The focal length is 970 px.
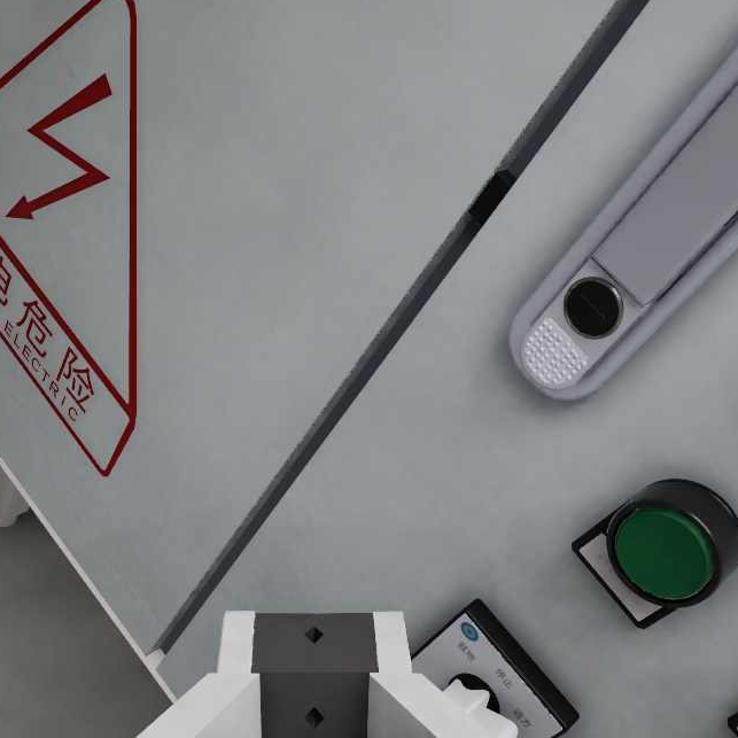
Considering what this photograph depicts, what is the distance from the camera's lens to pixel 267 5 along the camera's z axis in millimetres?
309

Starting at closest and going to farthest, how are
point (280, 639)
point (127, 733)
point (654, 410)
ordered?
1. point (280, 639)
2. point (654, 410)
3. point (127, 733)

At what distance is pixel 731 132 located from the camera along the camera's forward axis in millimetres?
224

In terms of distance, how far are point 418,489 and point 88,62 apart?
0.667 feet

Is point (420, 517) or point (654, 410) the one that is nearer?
point (654, 410)

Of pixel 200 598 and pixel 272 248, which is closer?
pixel 272 248

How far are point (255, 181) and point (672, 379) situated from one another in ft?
0.503

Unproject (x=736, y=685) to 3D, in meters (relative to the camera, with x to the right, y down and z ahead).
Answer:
(0.101, 0.088, 0.270)

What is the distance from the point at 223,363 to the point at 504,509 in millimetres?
125

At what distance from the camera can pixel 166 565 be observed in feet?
1.405

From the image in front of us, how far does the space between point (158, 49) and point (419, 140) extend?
0.374 ft

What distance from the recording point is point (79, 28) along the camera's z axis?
1.202ft

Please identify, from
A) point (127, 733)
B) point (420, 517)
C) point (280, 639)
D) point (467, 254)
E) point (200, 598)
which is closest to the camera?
point (280, 639)

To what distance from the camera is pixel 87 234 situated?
39.8cm

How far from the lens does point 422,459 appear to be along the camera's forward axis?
1.044ft

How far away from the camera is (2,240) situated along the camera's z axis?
43.8cm

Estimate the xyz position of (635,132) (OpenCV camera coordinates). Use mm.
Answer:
(65, -58, 248)

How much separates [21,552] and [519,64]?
4.064ft

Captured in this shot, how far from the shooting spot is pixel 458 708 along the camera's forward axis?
132mm

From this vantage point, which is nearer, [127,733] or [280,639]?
[280,639]

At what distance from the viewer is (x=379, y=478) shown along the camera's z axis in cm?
33.3

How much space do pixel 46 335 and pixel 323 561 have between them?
175 mm

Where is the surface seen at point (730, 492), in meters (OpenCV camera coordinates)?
(0.094, 0.033, 0.257)
